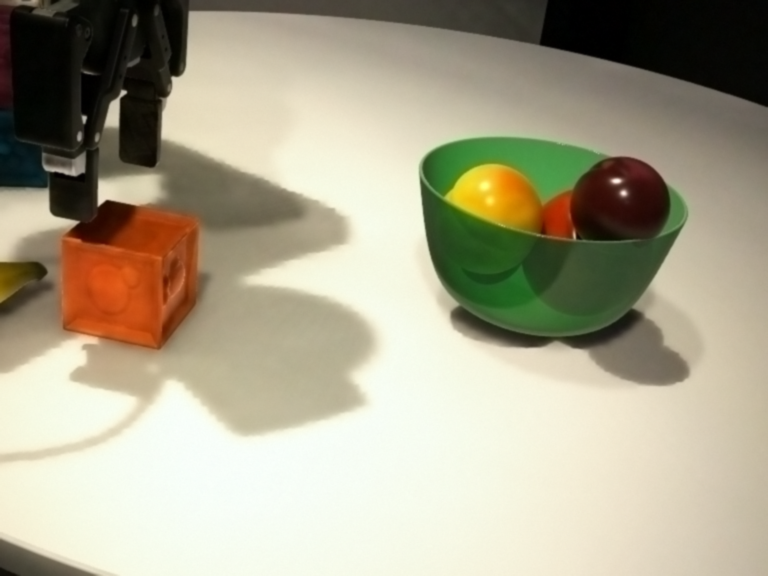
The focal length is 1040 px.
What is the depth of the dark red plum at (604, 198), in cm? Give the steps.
Actual size ≈ 5.0 cm
Opposite edges: (570, 198), (669, 198)
Apparent size = 669 - 570 = 99 px
Depth = focal length · actual size / apparent size = 1040 · 5.0 / 99 = 52.5 cm
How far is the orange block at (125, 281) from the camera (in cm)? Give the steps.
Actual size ≈ 7.4 cm
Opposite edges: (114, 340), (141, 207)
Apparent size = √((141 - 114)² + (340 - 207)²) = 136 px
Depth = focal length · actual size / apparent size = 1040 · 7.4 / 136 = 56.6 cm
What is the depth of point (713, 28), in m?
1.620
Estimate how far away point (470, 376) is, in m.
0.553
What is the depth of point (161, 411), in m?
0.490
